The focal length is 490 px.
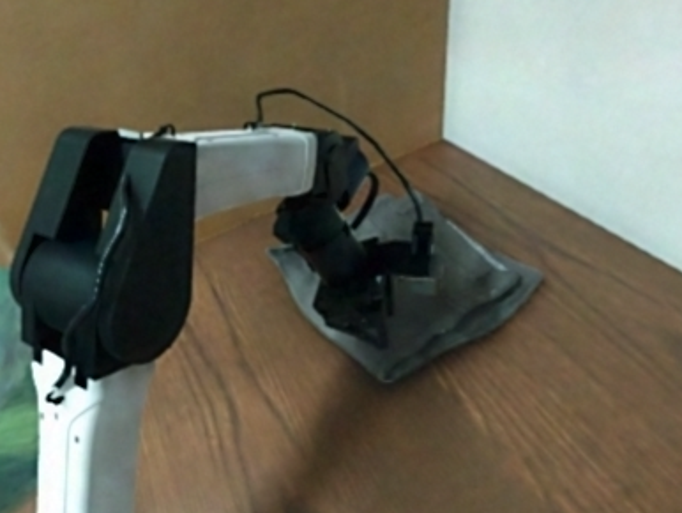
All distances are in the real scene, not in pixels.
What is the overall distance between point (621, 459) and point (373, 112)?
60.5 centimetres

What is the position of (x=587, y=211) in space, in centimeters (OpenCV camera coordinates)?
(34.5, -6.9, 81.3)

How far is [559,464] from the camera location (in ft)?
1.817

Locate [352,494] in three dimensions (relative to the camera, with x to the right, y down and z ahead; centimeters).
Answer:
(0.3, 24.7, 53.1)

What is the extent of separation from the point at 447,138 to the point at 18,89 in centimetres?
76.5

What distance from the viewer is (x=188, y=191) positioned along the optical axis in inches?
10.19

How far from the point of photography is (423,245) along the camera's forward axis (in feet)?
1.758

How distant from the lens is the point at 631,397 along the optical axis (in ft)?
1.988

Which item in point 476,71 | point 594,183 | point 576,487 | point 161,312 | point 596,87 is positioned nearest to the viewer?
point 161,312

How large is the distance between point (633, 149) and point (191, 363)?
0.639 meters

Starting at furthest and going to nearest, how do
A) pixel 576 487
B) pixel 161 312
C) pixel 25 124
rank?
pixel 25 124 > pixel 576 487 > pixel 161 312

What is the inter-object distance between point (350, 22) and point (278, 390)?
1.846 ft

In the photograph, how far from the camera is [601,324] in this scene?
0.677 meters

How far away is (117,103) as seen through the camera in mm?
635

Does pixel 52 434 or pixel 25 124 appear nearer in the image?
pixel 52 434

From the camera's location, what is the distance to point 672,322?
675 millimetres

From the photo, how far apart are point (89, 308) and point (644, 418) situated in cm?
57.7

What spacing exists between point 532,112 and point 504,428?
18.87 inches

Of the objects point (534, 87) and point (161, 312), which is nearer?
point (161, 312)

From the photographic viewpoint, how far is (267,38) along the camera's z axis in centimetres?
70.6

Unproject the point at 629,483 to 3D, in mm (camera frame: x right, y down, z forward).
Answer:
(260, 214, 541)

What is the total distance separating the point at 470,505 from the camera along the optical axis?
1.723 feet
